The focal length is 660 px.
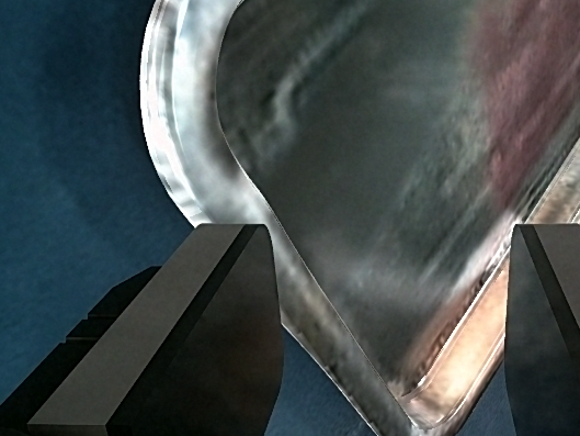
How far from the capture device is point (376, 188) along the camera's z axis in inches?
7.61

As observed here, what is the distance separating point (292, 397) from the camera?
19.1 centimetres

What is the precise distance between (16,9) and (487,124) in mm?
152

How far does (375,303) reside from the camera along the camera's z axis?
204 millimetres

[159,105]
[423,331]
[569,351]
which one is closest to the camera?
[569,351]

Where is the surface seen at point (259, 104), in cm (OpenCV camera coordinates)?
(-0.6, -2.6, 15.9)

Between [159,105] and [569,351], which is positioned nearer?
[569,351]

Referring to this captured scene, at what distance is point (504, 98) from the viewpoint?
0.232 m

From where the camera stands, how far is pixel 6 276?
133 mm

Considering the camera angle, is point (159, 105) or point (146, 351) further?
point (159, 105)

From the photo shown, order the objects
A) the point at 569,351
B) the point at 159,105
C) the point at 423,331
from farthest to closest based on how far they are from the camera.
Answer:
the point at 423,331, the point at 159,105, the point at 569,351

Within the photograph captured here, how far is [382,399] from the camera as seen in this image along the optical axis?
0.189 metres

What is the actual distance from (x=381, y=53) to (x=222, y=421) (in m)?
0.142

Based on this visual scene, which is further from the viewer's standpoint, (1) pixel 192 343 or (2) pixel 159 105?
(2) pixel 159 105

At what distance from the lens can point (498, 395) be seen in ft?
0.937

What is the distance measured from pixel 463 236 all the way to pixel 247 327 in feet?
0.575

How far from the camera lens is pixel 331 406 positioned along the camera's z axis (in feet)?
0.670

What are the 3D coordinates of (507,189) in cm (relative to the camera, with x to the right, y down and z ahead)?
(8.4, -1.1, 24.6)

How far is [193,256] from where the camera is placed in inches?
2.64

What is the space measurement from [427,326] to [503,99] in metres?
0.086

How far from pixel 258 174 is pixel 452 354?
0.117 metres

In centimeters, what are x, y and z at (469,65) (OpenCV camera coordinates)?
(5.9, -5.0, 21.3)

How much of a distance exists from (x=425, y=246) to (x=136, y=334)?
172 mm
